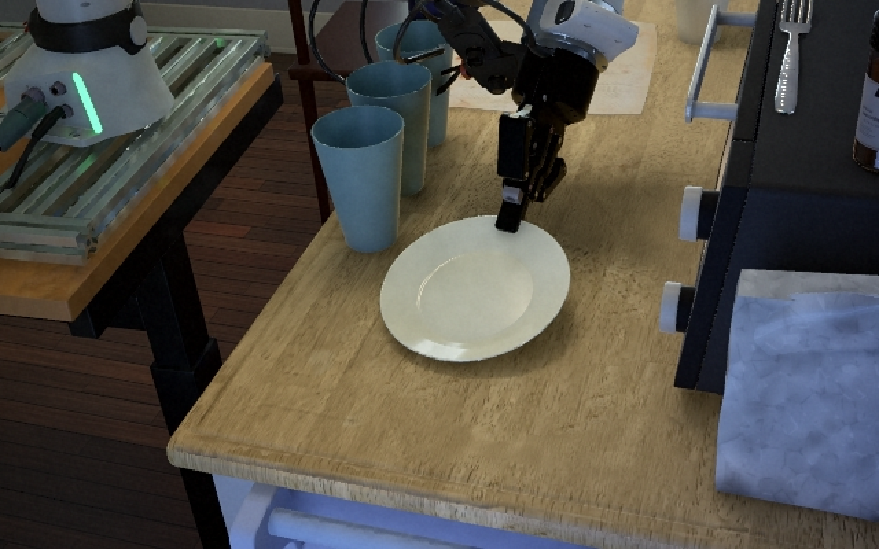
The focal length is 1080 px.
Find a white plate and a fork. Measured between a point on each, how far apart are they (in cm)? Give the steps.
White plate: pixel (441, 286), depth: about 98.4 cm
Fork: pixel (791, 81), depth: about 84.4 cm
Difference in the image plane: about 31.8 cm
Depth difference = 98.4 - 84.4 = 14.0 cm
Total distance = sqrt(difference in the image plane^2 + depth difference^2) = sqrt(31.8^2 + 14.0^2) = 34.7 cm
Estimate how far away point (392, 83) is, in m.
1.140
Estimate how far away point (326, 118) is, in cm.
103.9
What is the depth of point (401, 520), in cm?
85.6
